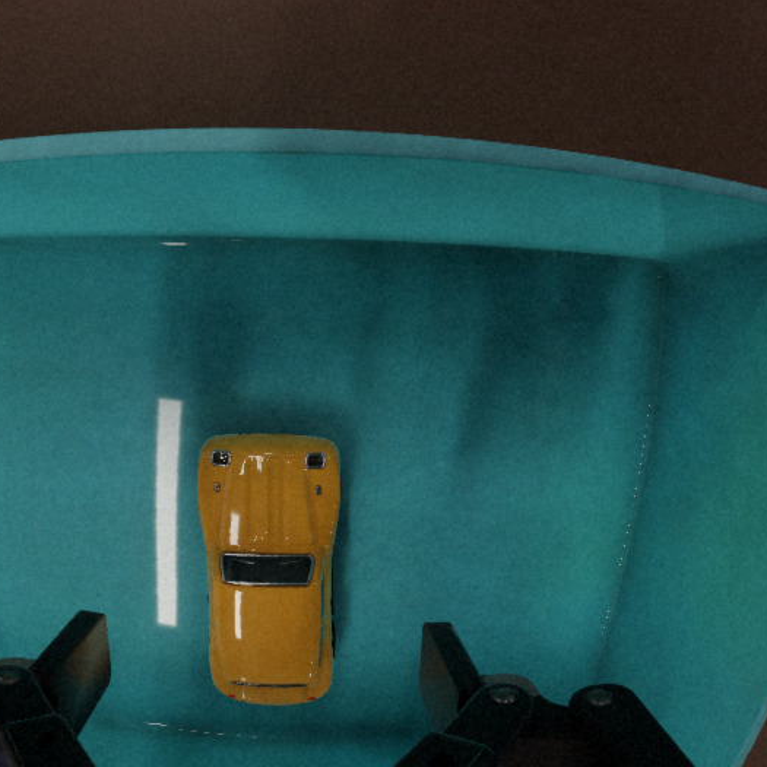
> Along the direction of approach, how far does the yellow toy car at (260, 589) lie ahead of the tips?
1.9 centimeters
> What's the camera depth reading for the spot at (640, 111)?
19.5 centimeters
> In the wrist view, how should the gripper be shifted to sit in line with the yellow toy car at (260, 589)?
0.3 centimeters to the left, 0.8 centimeters up
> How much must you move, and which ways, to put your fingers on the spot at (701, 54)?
18.3 centimeters to the right, 21.2 centimeters up, 2.8 centimeters forward
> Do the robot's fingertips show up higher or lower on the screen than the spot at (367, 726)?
Higher
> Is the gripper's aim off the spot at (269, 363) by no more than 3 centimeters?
No
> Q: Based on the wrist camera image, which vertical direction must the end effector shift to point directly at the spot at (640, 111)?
Up
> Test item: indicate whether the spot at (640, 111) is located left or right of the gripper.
Right
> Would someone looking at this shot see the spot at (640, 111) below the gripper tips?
No
